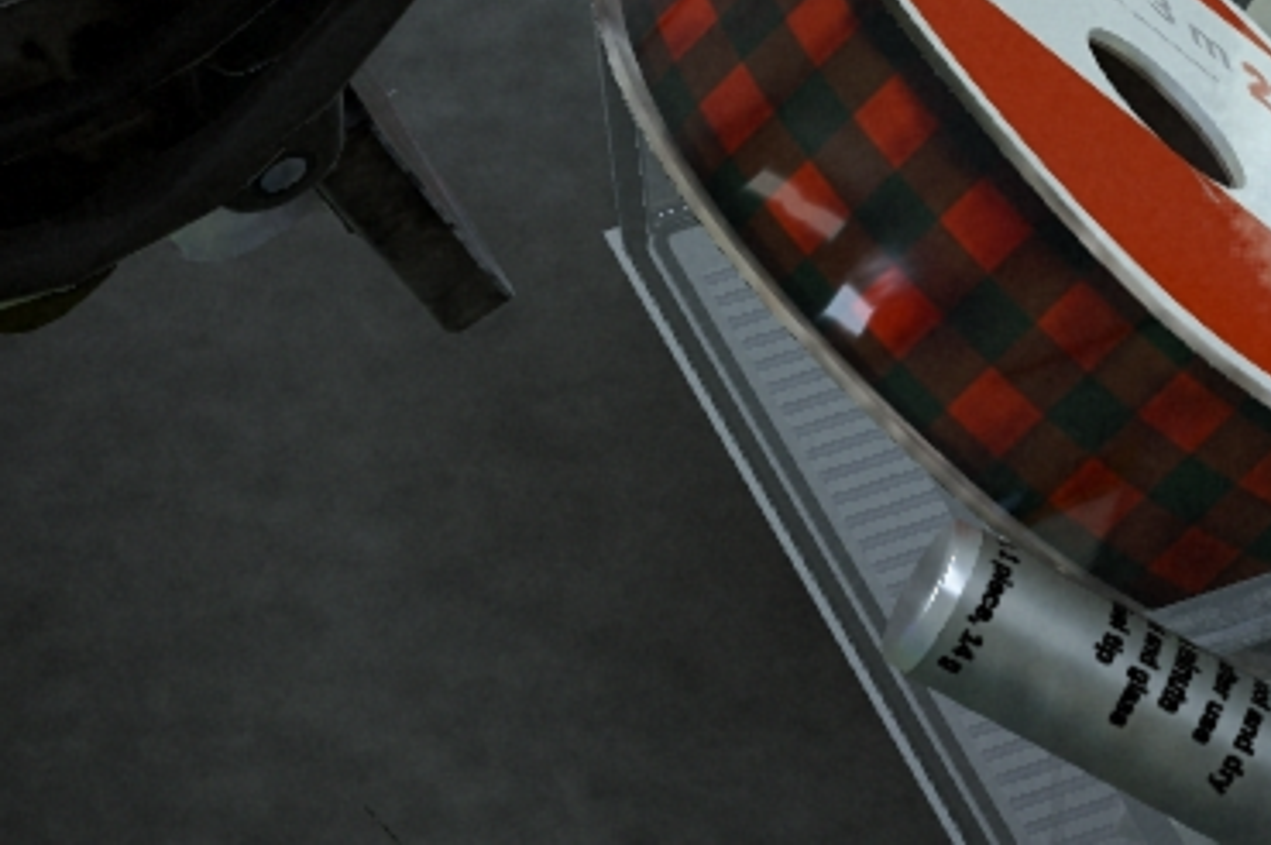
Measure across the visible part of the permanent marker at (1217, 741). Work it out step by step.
Actual size ~ 1.4 cm
Endpoints: (1175, 820), (1253, 676)
Size in the image = sqrt((1253 - 1175)**2 + (820 - 676)**2) = 164 px
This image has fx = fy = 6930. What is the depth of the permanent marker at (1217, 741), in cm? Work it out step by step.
Depth = focal length * actual size / size in the image = 6930 * 1.4 / 164 = 59.2 cm
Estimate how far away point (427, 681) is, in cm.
67.8
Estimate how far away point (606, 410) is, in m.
0.70
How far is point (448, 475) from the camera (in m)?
0.69
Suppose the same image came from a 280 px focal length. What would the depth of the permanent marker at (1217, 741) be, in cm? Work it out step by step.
Depth = focal length * actual size / size in the image = 280 * 1.4 / 164 = 2.4 cm
